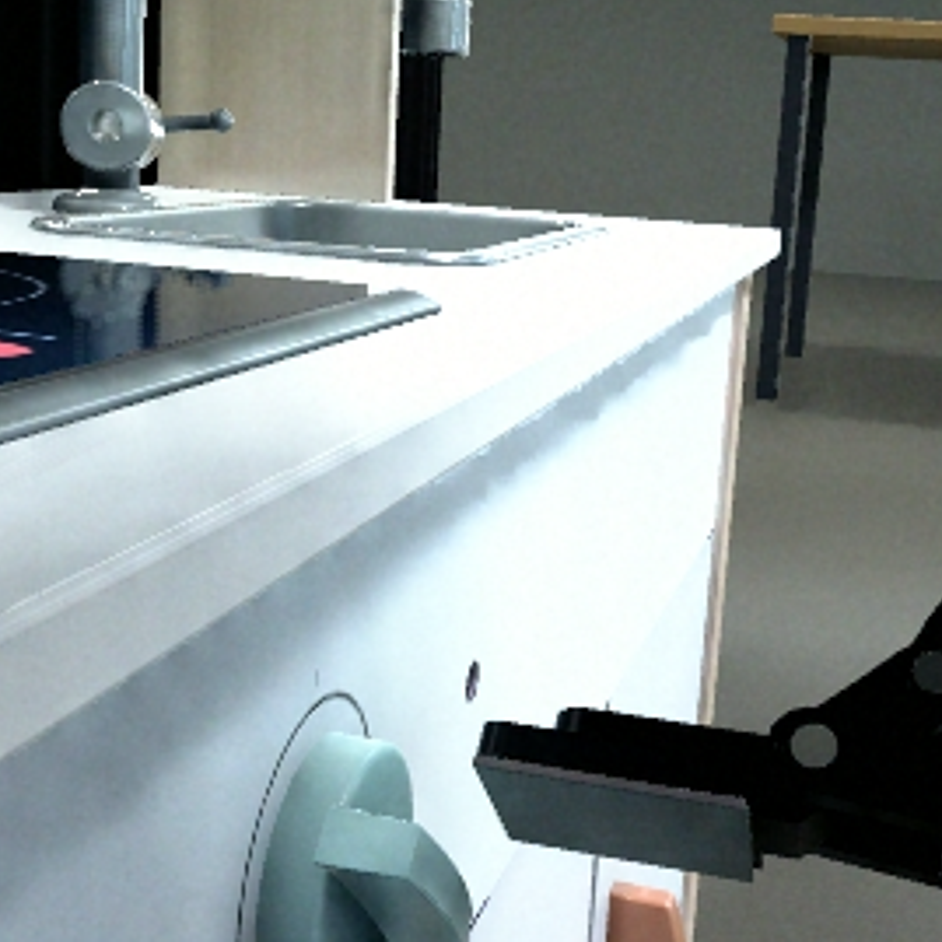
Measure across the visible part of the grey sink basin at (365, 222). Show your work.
Physical span ≈ 14.6 cm
Opposite edges: (98, 212), (560, 247)
Span in pixels = sqrt((560 - 98)^2 + (247 - 212)^2) = 463 px
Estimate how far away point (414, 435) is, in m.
0.213
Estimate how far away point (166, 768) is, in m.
0.178
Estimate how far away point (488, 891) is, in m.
0.337
